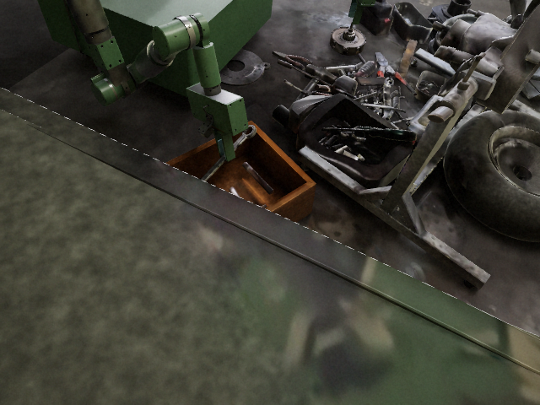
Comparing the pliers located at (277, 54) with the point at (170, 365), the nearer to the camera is the point at (170, 365).
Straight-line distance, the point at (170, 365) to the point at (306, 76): 1.146 m.
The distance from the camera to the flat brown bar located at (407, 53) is 1.463 m.
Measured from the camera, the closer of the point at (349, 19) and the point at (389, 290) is the point at (389, 290).
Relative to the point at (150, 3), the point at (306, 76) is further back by 0.271 m.
